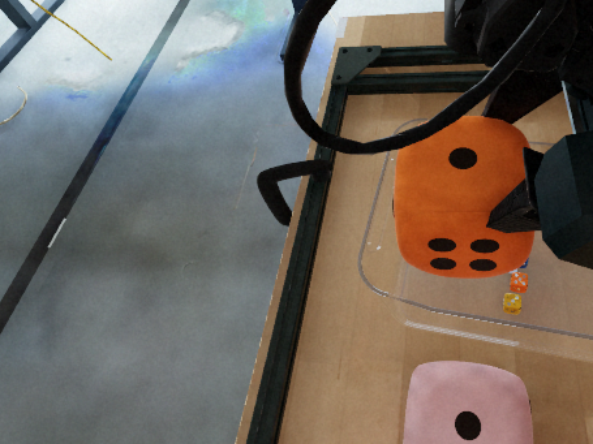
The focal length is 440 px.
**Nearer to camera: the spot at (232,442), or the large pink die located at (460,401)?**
The large pink die located at (460,401)

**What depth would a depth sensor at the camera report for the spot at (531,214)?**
19.0 centimetres

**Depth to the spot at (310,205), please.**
47.9 centimetres

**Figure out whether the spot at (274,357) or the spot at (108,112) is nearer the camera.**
The spot at (274,357)

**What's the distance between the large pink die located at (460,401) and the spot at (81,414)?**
124.5 centimetres

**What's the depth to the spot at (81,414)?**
129.1 centimetres

